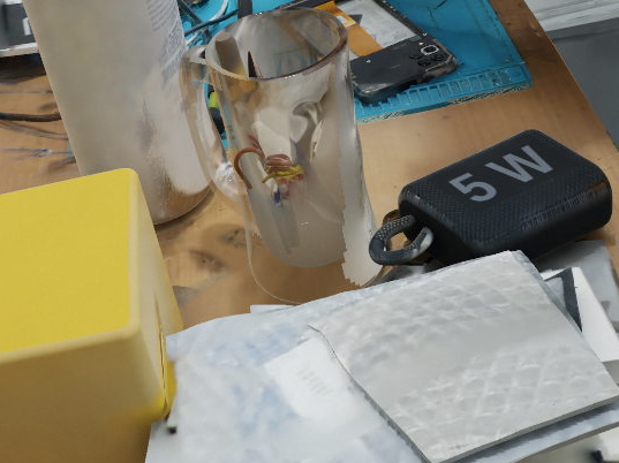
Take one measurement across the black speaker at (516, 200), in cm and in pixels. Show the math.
Real size ≈ 12.4 cm
Endpoints: (378, 264), (596, 164)
Size in pixels = √((596 - 378)² + (264 - 164)²) = 240 px
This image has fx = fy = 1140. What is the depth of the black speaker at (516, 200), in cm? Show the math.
Depth = focal length × real size / size in pixels = 1140 × 12.4 / 240 = 58.9 cm
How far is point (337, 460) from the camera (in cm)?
45.5
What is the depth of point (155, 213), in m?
0.687
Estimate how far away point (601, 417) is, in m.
0.441
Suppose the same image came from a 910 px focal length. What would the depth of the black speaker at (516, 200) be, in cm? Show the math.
Depth = focal length × real size / size in pixels = 910 × 12.4 / 240 = 47.0 cm
